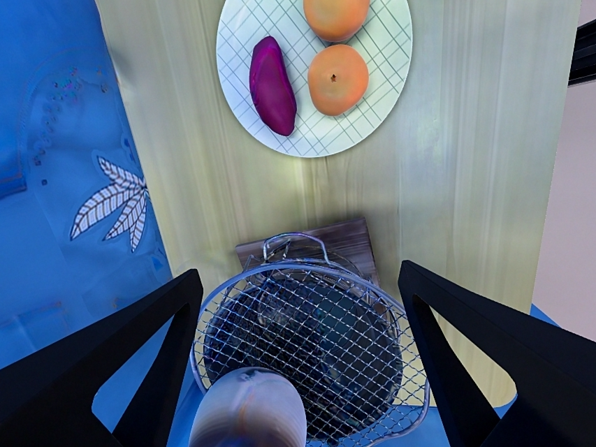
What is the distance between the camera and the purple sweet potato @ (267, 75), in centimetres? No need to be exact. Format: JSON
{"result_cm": 32}
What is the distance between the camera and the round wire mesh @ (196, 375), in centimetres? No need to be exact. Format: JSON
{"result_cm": 30}
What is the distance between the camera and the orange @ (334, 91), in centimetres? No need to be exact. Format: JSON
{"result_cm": 30}
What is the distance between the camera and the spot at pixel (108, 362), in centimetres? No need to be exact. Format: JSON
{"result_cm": 6}
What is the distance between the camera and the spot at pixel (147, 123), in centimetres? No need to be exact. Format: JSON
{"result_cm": 41}
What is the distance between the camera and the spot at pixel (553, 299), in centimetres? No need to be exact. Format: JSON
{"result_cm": 115}
